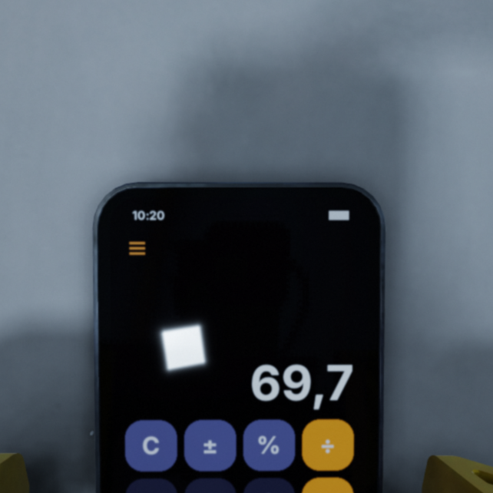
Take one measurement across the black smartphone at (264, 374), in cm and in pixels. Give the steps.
Actual size ~ 7.5 cm
Opposite edges: (93, 374), (384, 374)
Apparent size = 384 - 93 = 291 px
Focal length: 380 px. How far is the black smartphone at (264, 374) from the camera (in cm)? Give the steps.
Depth = focal length * actual size / apparent size = 380 * 7.5 / 291 = 9.8 cm
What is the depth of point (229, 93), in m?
0.107
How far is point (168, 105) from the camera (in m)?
0.107
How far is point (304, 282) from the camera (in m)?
0.098
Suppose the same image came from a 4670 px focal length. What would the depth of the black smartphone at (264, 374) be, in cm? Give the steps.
Depth = focal length * actual size / apparent size = 4670 * 7.5 / 291 = 120.4 cm
